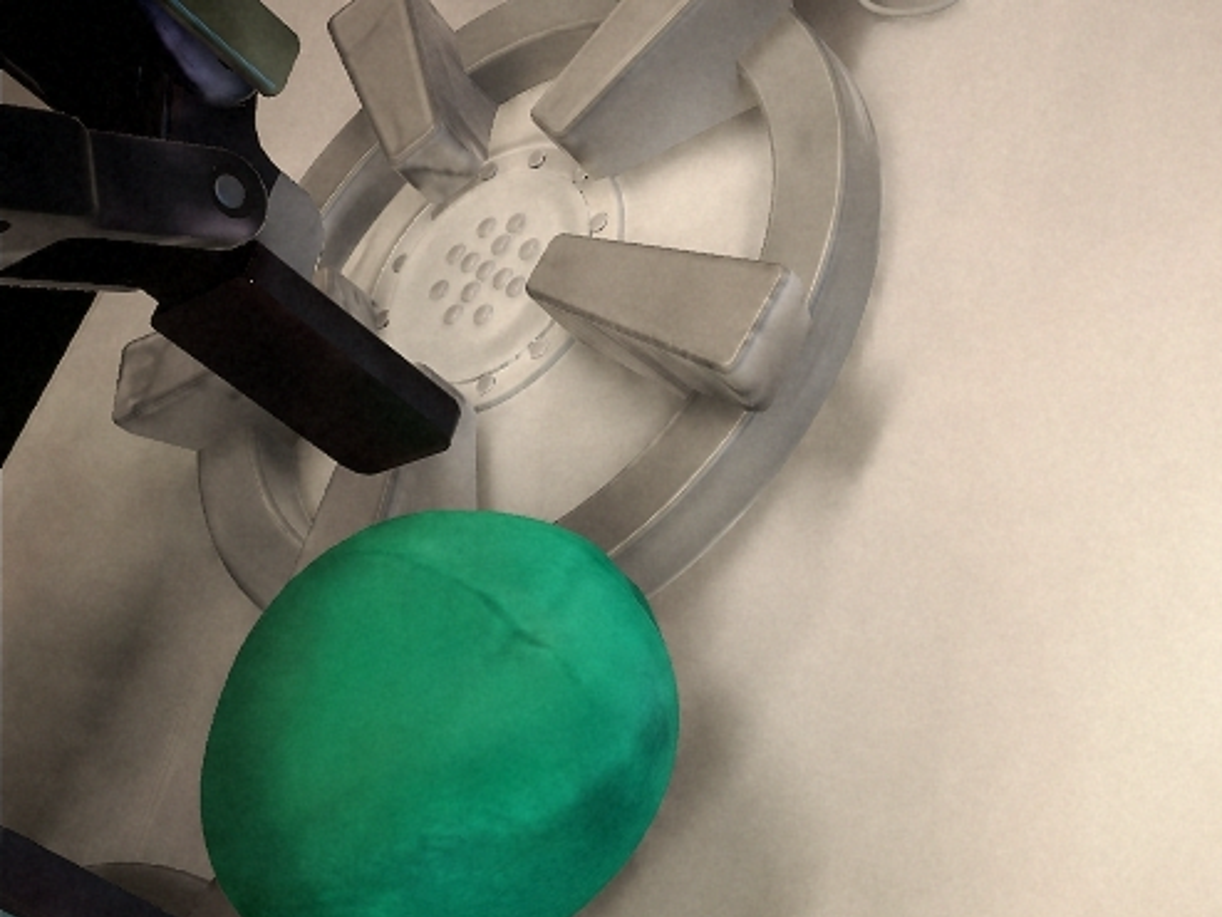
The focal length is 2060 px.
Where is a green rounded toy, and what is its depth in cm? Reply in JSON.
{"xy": [390, 759], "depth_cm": 23.6}
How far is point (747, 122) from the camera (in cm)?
33.4
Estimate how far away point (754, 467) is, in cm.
30.0
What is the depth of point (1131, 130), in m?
0.296
